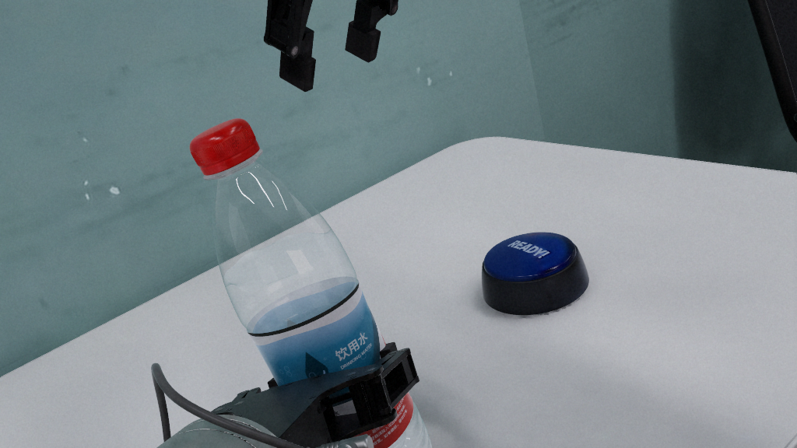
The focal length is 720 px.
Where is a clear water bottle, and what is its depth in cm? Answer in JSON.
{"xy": [286, 269], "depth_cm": 35.3}
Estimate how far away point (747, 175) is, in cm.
69.0
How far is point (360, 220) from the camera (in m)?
0.83
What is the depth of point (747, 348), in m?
0.47
